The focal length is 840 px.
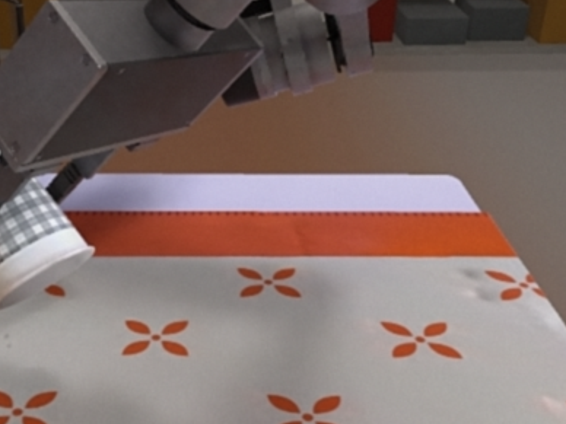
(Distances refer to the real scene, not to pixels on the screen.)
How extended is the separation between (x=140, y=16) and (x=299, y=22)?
8.70 inches

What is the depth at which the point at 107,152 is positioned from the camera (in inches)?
20.19

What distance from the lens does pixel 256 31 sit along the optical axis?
62.4 cm

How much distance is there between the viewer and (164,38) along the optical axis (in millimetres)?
420

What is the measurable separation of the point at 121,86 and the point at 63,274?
7.64 inches

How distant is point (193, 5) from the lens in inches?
15.98

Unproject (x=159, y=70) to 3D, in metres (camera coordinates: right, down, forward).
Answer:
(-0.061, -0.071, 0.415)

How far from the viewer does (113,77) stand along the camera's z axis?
1.251 ft

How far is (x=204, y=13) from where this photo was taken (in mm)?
409

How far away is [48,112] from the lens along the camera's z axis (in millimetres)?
381

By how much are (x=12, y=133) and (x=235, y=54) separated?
0.140m

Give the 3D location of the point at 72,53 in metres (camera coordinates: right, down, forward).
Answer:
(-0.094, -0.072, 0.368)

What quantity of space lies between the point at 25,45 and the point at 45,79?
19mm

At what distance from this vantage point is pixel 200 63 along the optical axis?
447mm

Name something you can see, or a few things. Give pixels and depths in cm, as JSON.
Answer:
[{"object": "grey checked paper cup", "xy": [13, 249], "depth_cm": 48.1}]
